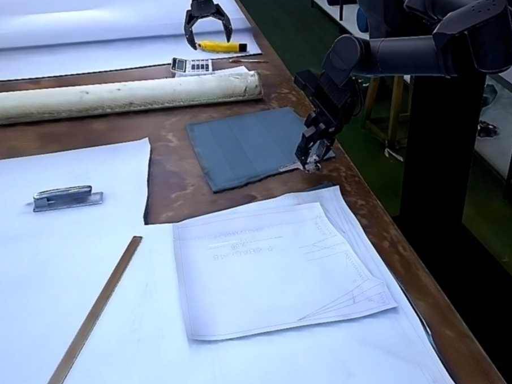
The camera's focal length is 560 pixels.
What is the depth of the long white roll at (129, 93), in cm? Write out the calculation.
Physical size: about 9.3 cm
Edge pixels: (129, 82), (131, 111)
Apparent size = sqrt((131 - 129)^2 + (111 - 82)^2) = 29 px
Depth = focal length * physical size / apparent size = 560 * 9.3 / 29 = 179.6 cm
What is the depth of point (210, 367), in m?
0.926
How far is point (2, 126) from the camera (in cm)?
172.9
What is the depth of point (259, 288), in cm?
108.8
